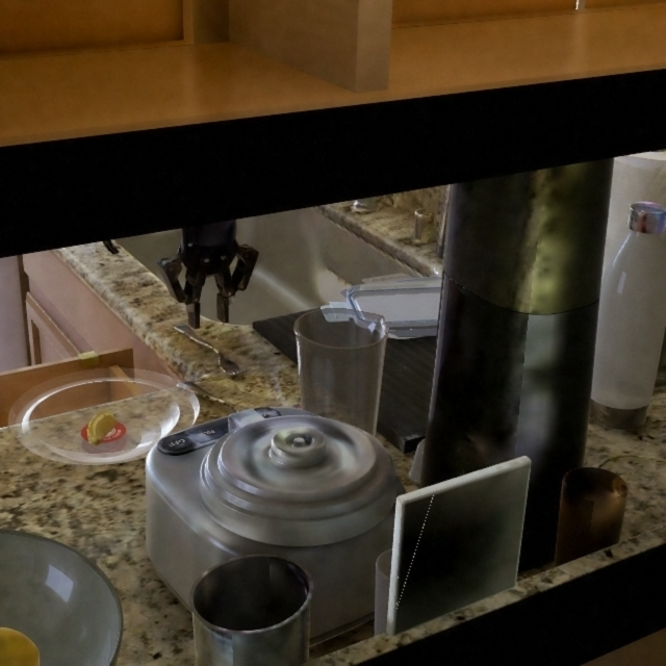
Operator: Give the depth of the clear round dish @ <136, 411> relative to the camera. I need it in m.
Robot: 1.39 m.
Operator: Measured from the camera, is the spot at <530, 395> farther than the spot at <306, 272>?
Robot: Nope.
Operator: how far between the spot at <585, 267> and the clear round dish @ <136, 411>
I need it in m.
Robot: 0.62 m.
